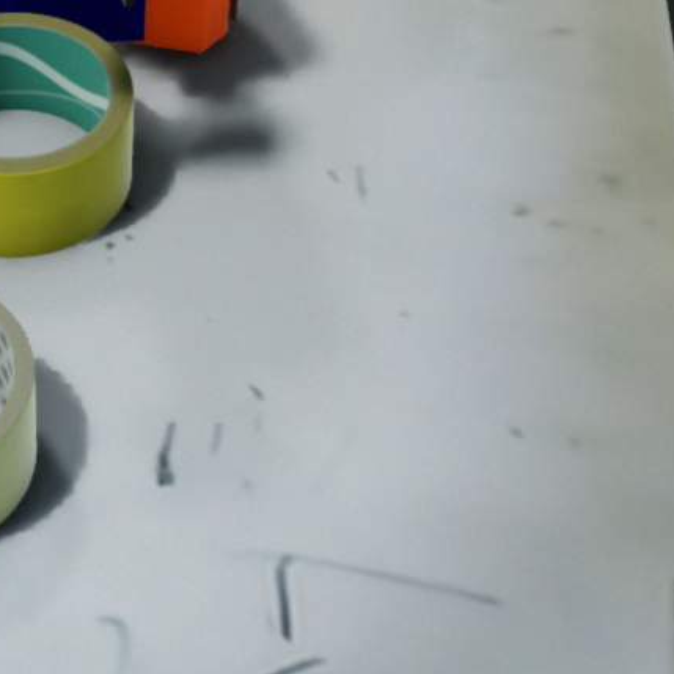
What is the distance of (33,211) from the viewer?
26.78 inches

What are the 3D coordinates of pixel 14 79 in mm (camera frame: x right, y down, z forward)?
(-132, -106, 739)

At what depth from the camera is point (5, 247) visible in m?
0.692

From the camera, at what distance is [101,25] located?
773 millimetres

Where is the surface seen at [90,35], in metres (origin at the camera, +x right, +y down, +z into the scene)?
(-0.098, -0.120, 0.719)

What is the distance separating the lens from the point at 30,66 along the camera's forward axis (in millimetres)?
734

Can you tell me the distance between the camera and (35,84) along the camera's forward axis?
74.1 cm

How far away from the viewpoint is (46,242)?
0.695 meters

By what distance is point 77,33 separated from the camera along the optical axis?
0.719 metres

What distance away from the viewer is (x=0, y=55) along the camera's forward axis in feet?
2.390

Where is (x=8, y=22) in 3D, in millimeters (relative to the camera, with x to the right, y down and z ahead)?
(-131, -126, 719)

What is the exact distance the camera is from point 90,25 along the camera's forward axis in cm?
77.2
